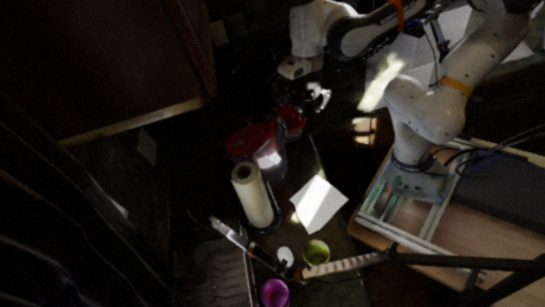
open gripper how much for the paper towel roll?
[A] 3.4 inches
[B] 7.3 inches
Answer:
[A] 3.4 inches
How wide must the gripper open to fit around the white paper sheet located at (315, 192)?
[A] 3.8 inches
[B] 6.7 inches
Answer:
[B] 6.7 inches
